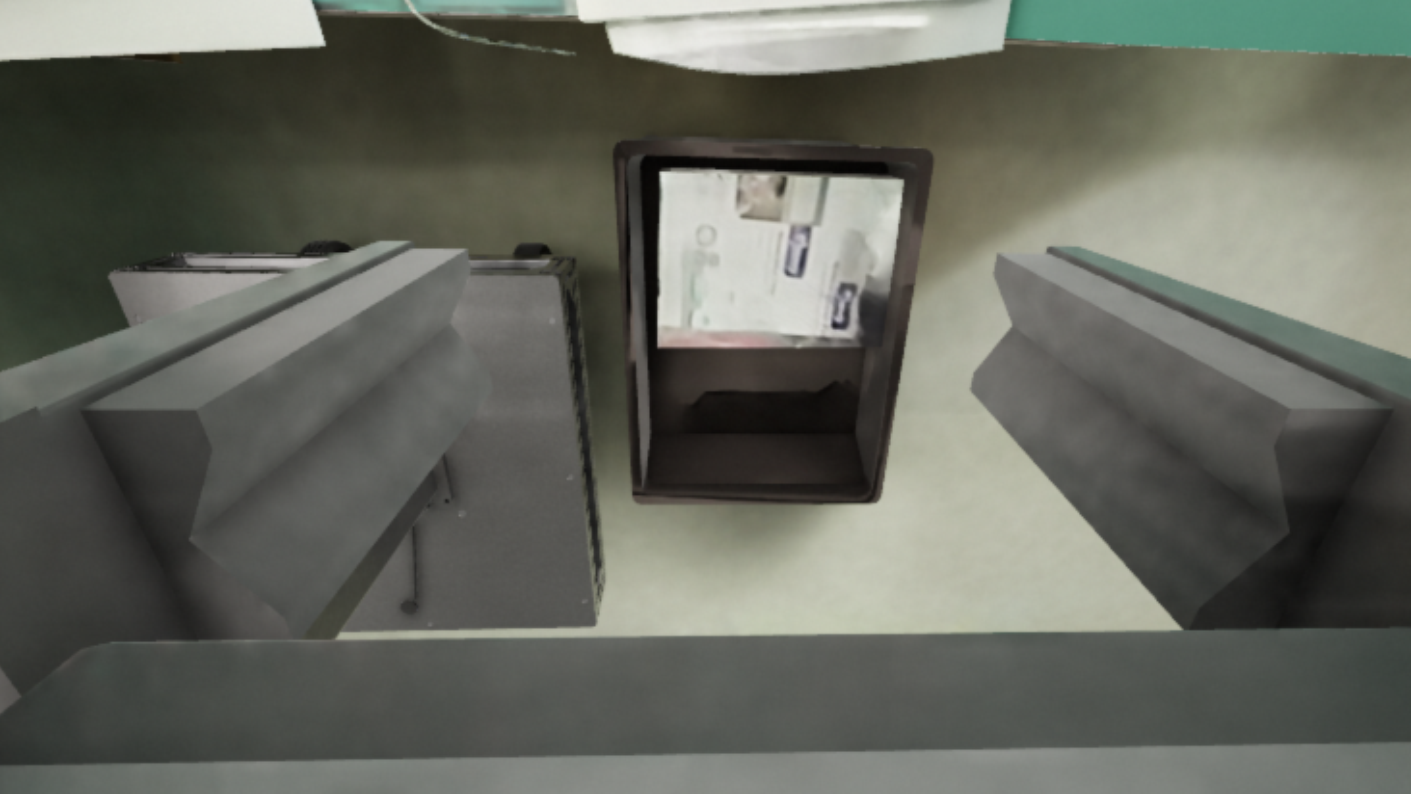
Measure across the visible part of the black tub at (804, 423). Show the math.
Physical size ≈ 52.4 cm
Opposite edges: (772, 139), (772, 504)
Size in the image = 504 - 139 = 365 px
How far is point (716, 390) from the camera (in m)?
1.103
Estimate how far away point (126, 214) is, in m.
1.182
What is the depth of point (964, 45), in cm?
51.5
